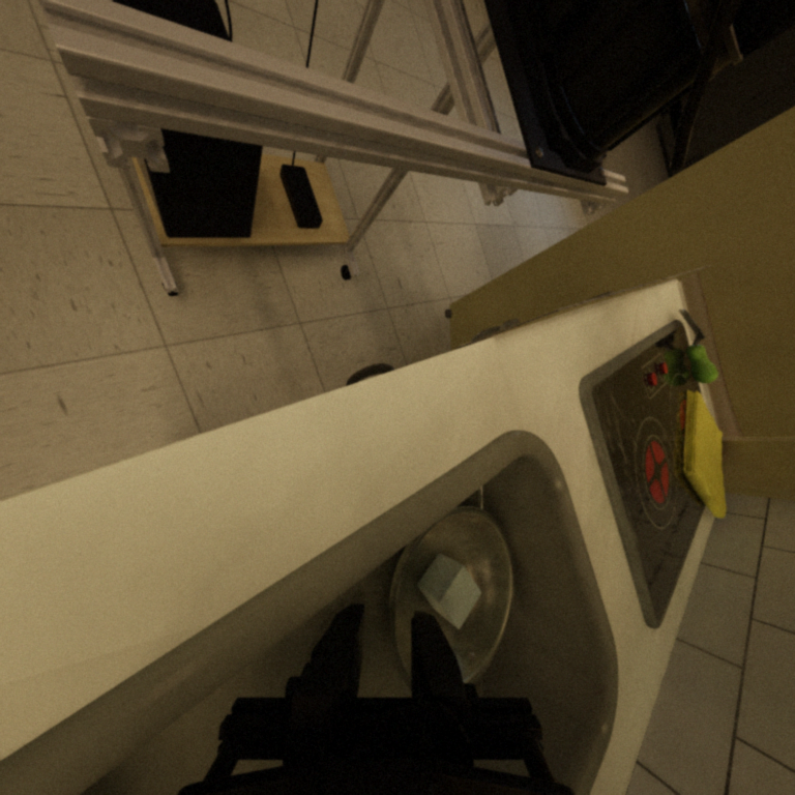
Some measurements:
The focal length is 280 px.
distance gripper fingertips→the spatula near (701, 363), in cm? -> About 41.2 centimeters.
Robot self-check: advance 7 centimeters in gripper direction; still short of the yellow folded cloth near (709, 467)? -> Yes
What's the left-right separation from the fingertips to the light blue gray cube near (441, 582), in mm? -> I'd say 31 millimeters to the right.
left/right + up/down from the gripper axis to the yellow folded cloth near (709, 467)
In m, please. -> Shift 0.337 meters to the right and 0.058 meters up.
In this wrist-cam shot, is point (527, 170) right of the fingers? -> Yes
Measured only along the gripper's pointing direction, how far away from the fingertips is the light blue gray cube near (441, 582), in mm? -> Roughly 34 millimeters.
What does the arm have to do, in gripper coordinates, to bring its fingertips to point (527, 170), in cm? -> The hand-frame displacement from the fingertips to point (527, 170) is 10.3 centimeters to the right, 28.9 centimeters up and 3.8 centimeters forward.
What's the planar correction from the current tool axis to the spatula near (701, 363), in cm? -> To line the gripper up with the spatula near (701, 363) in its own frame, it should move 34.2 centimeters to the right and 17.0 centimeters up.
